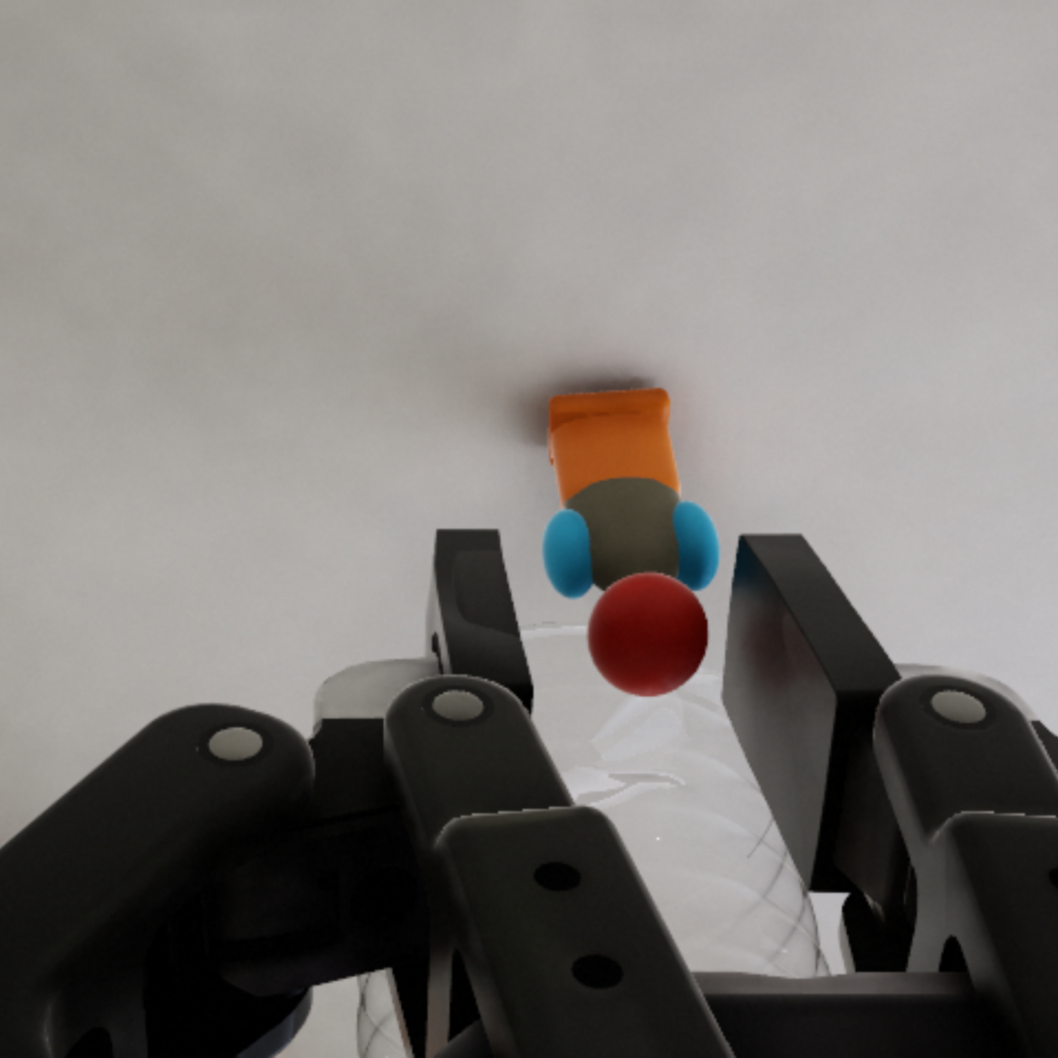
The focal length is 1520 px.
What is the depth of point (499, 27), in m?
0.158
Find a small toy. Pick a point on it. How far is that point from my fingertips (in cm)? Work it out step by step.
Where the fingertips would meet: at (609, 607), depth ≈ 17.1 cm
Small toy: at (649, 655), depth ≈ 16.0 cm
Forward = object depth - fingertip depth = 16.0 - 17.1 = -1.1 cm
Right of the fingertips ≈ 0.3 cm
Down from the fingertips ≈ 0.5 cm
Distance = √(forward² + right² + down²) = √((-1.1)² + 0.3² + 0.5²) = 1.2 cm
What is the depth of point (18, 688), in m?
0.227
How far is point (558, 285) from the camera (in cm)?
17.9
